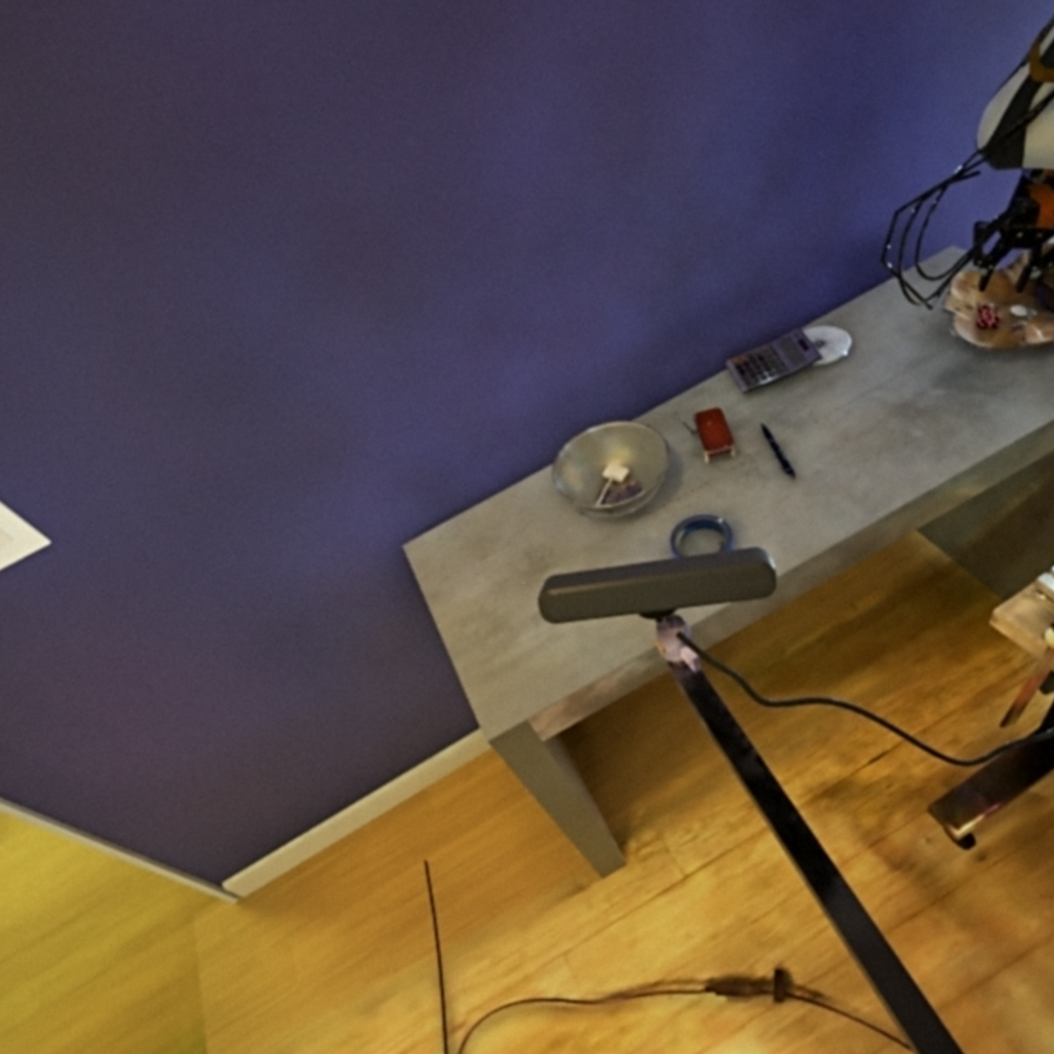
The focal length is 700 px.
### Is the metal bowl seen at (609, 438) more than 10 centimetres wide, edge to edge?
yes

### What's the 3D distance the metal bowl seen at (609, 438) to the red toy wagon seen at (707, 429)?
17 centimetres

